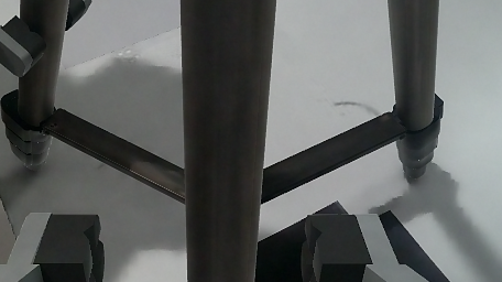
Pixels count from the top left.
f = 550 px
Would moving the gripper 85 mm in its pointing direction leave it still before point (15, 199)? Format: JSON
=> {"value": true}
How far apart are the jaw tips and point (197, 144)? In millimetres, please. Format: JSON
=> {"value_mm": 20}
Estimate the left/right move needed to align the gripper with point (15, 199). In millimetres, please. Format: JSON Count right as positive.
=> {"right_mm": -130}
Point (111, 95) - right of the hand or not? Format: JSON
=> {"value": false}
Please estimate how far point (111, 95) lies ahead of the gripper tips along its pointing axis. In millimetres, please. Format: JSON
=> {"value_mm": 294}
